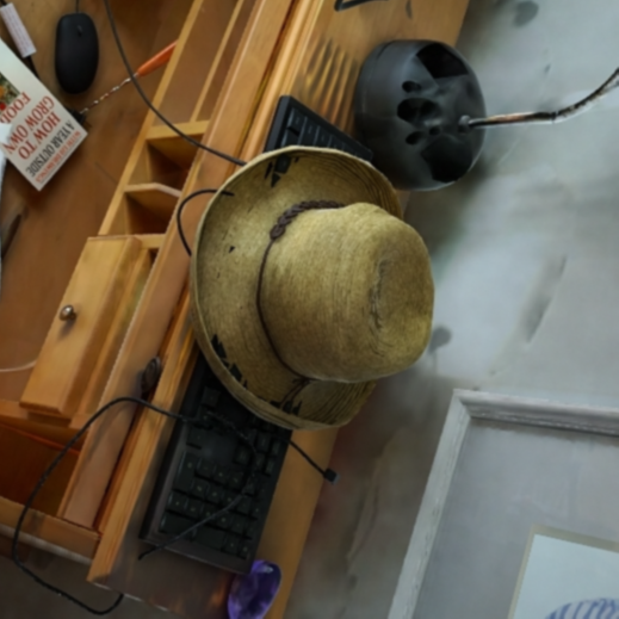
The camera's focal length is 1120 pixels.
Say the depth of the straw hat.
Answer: 99.8 centimeters
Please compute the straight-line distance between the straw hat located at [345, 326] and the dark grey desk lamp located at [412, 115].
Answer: 30.1 centimeters
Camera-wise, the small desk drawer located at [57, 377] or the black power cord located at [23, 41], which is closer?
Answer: the small desk drawer
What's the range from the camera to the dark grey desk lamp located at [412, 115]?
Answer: 119.5 centimeters
